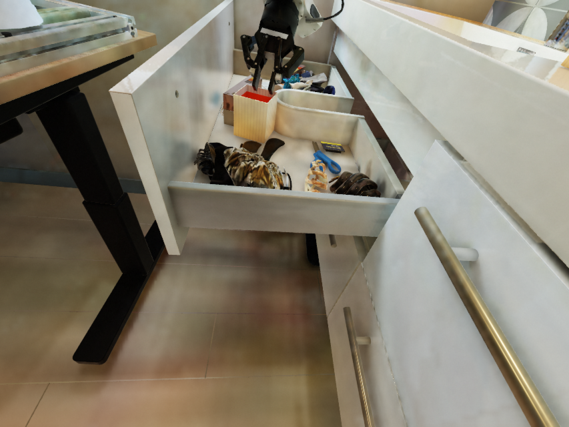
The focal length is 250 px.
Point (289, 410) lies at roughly 725mm from the camera.
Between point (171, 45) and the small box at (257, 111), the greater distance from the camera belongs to the small box at (257, 111).
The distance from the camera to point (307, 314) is 932mm.
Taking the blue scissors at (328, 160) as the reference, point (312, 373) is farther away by 272mm.
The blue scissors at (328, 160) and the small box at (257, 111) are 179mm apart.
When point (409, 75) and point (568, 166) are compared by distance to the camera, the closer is point (568, 166).
